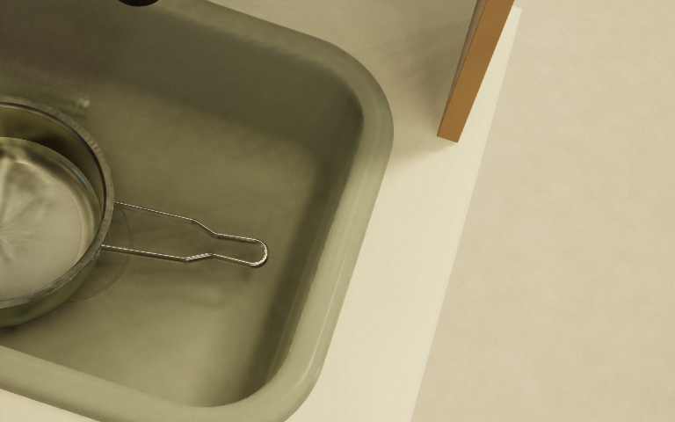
How far is it from the surface at (17, 47) over to the silver pan at (42, 231)? Measure in m. -> 0.085 m
For the silver pan at (42, 231) and the surface at (660, 166), which is farther from the camera? -> the surface at (660, 166)
Compute the depth of the surface at (263, 42) in camera coordinates. Measure in m. -> 0.511 m
I'd like to know how much farther the surface at (622, 202) is than the surface at (17, 47) from where the camera is. Measure in m. -> 0.782 m
Please verify whether the lens is less than 2 m from the surface at (586, 326). Answer yes or no. -> yes
Could you work out the distance between the surface at (574, 95) and the surface at (52, 214)? Measure in m. -> 0.954 m
